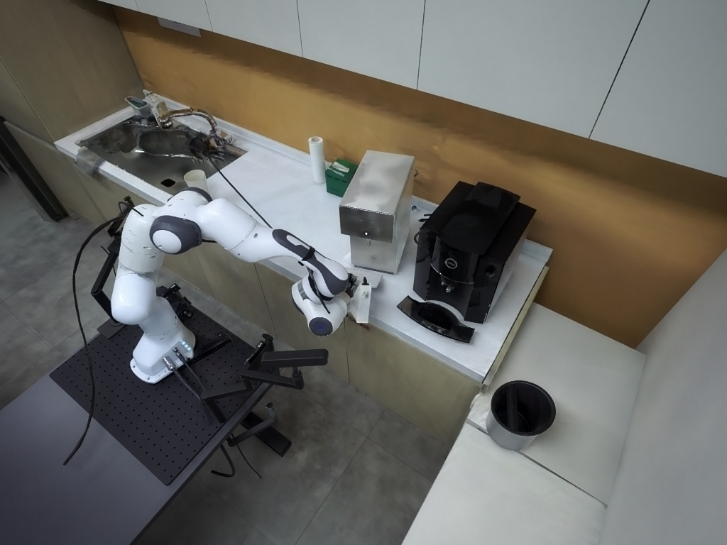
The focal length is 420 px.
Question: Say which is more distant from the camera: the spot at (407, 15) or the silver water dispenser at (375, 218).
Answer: The silver water dispenser at (375, 218).

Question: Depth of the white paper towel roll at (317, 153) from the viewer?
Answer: 6.1 feet.

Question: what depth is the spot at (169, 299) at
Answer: 5.5 feet.

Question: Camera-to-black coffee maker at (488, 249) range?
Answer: 4.1 feet.

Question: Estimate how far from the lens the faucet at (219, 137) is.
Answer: 7.1 feet.

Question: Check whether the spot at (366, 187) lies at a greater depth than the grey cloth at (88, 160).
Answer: No.

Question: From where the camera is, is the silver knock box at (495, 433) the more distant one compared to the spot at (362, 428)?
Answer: No.

